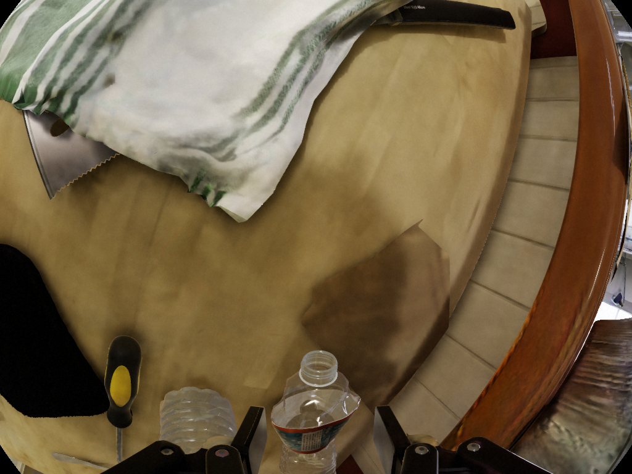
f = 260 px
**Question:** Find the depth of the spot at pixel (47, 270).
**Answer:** 0.108 m.

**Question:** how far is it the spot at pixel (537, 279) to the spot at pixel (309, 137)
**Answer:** 0.308 m.

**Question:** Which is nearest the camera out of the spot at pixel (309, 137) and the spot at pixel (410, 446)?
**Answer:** The spot at pixel (410, 446).

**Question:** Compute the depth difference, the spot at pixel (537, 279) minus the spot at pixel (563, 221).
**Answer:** 0.131 m.

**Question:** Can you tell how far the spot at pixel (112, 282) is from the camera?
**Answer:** 0.131 m.

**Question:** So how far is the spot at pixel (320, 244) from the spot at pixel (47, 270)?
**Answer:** 0.200 m.

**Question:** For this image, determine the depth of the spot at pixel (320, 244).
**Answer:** 0.182 m.

